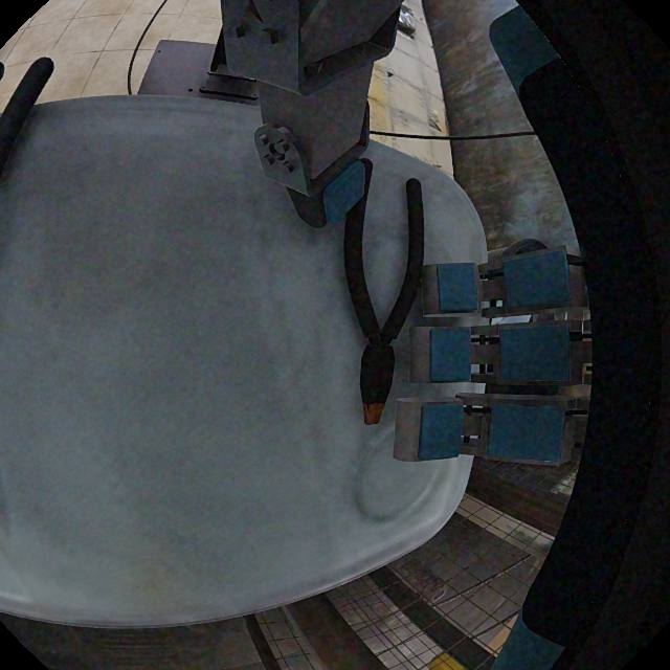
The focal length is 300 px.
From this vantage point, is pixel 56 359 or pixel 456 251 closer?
pixel 56 359

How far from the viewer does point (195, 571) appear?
0.340ft

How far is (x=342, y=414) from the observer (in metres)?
0.134

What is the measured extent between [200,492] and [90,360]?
6.8cm

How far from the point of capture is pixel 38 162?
0.061 meters

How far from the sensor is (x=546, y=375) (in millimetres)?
99

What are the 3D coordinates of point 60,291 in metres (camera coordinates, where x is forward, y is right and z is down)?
(0.075, -0.097, -0.015)

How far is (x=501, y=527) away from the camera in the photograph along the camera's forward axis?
125.5cm

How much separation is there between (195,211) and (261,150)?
0.035m

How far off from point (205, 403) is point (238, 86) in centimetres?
90.2

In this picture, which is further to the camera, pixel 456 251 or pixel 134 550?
pixel 456 251

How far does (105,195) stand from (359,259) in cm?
10.4

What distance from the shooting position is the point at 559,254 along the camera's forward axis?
9.9 cm

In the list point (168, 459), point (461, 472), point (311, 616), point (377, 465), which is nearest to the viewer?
point (168, 459)

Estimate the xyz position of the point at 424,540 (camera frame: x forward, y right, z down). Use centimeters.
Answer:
(17.8, 6.5, 14.9)

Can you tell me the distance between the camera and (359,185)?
10.5cm

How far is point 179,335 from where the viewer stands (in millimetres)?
99
